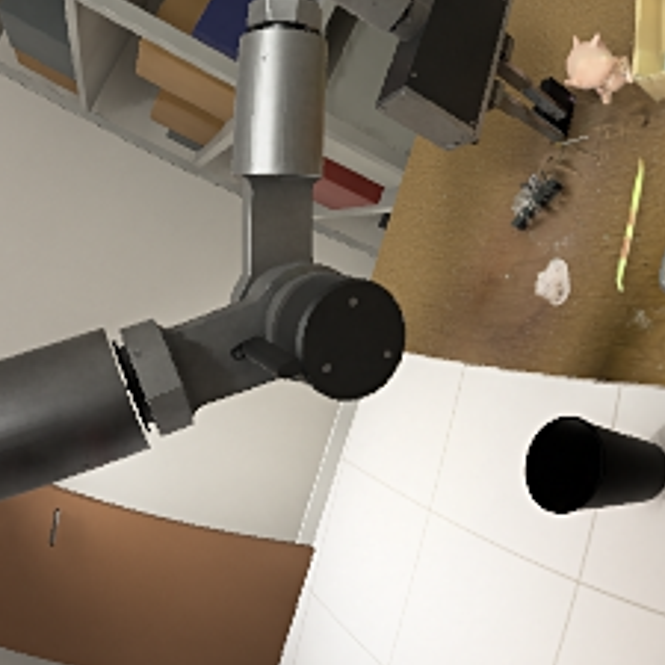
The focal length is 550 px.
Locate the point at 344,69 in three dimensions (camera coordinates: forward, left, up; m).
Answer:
(1.001, -0.011, 0.518)

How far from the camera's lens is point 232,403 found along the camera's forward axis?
2.04 metres

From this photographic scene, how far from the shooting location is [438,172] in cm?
71.8

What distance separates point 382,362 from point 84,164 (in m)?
1.76

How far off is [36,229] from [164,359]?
172.4 cm

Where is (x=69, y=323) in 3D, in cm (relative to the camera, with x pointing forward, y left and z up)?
(177.2, 91.2, -2.0)

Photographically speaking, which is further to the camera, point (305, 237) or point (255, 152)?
point (305, 237)

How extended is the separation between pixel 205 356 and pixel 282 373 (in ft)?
0.18

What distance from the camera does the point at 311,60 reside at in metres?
0.31

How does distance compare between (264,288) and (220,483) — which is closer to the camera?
(264,288)

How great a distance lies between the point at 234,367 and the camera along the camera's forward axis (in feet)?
0.98

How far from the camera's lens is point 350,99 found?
1016mm

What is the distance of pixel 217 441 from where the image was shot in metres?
2.04

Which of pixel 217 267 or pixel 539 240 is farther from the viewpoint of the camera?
pixel 217 267

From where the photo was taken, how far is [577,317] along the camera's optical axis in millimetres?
438

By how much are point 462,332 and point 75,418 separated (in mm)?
428

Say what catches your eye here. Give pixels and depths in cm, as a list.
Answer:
- black tapered container [560,480]: 102.8 cm

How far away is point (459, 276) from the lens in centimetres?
61.0
